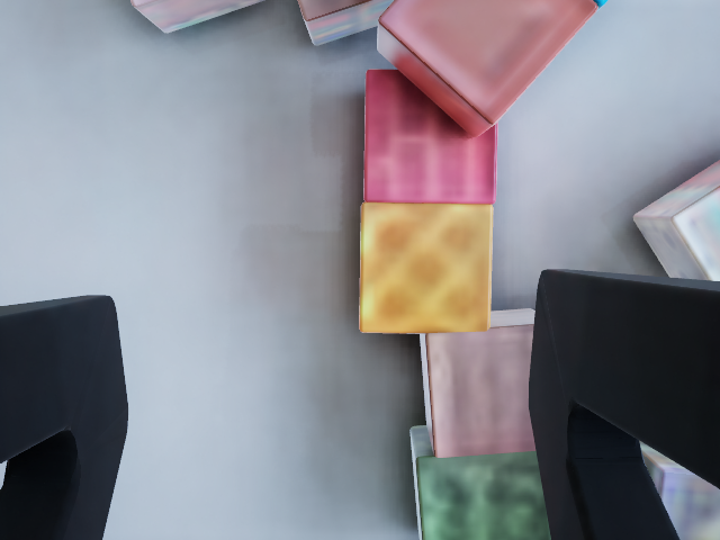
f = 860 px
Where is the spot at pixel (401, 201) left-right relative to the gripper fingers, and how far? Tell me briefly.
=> It's 1.0 centimeters to the right.
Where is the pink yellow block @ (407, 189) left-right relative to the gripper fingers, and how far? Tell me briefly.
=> It's 1.1 centimeters to the right.
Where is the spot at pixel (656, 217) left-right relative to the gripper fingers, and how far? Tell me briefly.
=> It's 5.1 centimeters to the right.
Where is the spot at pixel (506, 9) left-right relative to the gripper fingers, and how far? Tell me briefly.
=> It's 2.2 centimeters to the right.
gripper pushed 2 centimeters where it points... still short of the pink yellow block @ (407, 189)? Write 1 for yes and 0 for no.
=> 1
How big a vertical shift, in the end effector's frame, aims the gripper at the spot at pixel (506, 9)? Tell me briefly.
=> Shift 2.7 centimeters up to line up.
